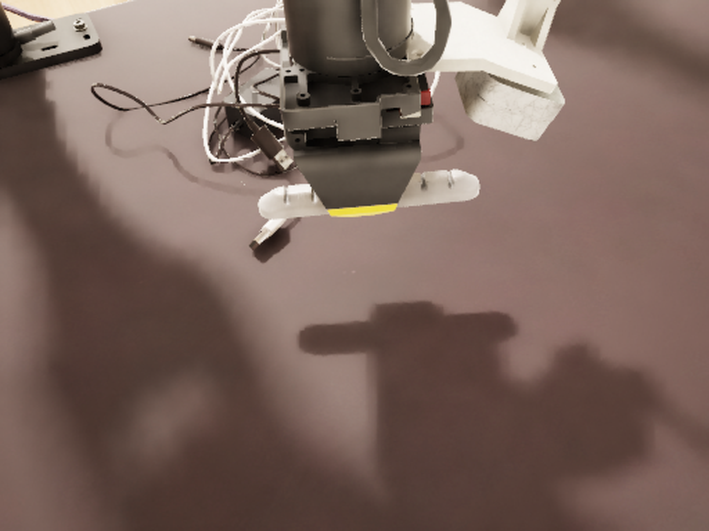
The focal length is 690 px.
Of the two, the surface at [38, 480] and the surface at [104, 263], the farther is the surface at [104, 263].
The camera's distance to the black cable at [274, 147] is greater than its distance to the surface at [645, 260] by 6.9 cm.
Depth-wise, the surface at [573, 6] exceeds the surface at [29, 257] by 20.2 cm.
Comparing the surface at [297, 477] and the white cable at [279, 20], the more distant object is the white cable at [279, 20].
Measured from the camera, the surface at [114, 162] is 53.5 cm away.
The distance separating the white cable at [279, 20] and the black cable at [274, 147] is roughly 9.4 cm.
